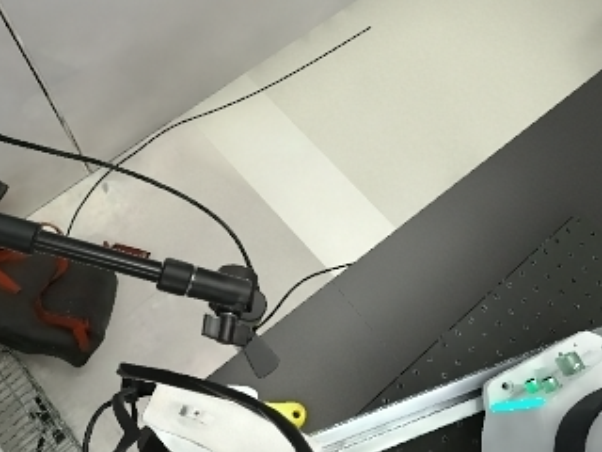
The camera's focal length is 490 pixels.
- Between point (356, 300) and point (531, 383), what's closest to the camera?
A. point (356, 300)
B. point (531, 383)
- B.
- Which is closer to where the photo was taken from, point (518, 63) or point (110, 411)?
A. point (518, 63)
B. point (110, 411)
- B.
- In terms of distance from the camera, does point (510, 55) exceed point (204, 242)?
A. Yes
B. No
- A.
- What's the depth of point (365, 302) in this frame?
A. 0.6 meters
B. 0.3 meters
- A.
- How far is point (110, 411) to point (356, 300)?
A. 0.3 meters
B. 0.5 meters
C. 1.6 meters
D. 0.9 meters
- D.
